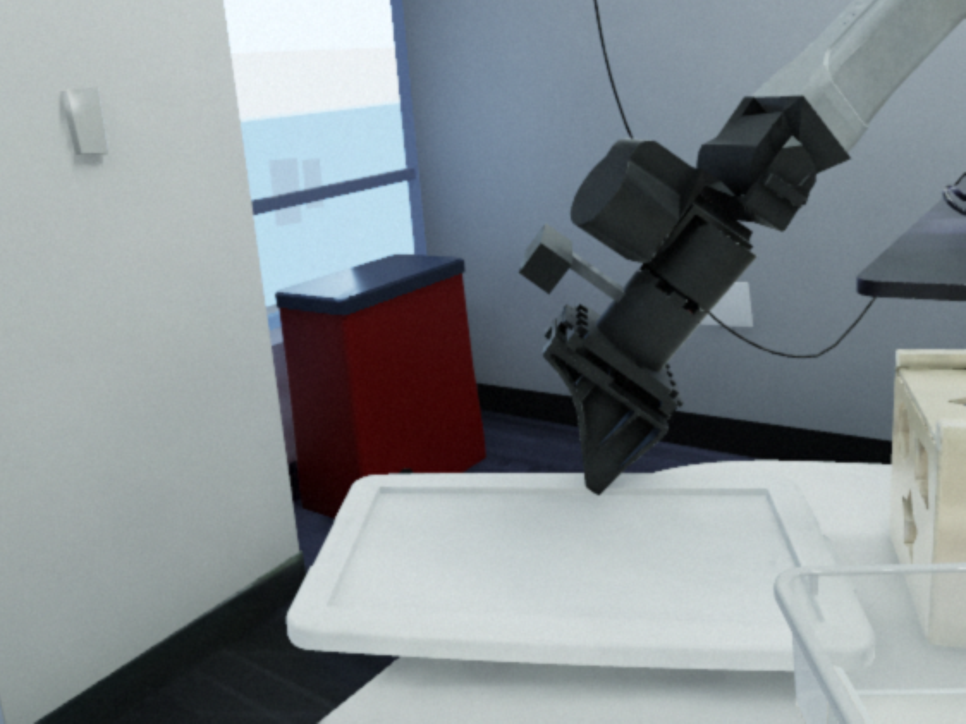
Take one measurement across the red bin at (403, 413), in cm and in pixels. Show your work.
Actual size: about 55.9 cm
Opposite edges: (288, 396), (474, 372)
Size in the image = sqrt((474 - 288)^2 + (396 - 372)^2) = 188 px
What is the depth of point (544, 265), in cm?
57.6
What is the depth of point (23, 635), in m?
1.499
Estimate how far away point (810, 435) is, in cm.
236.3
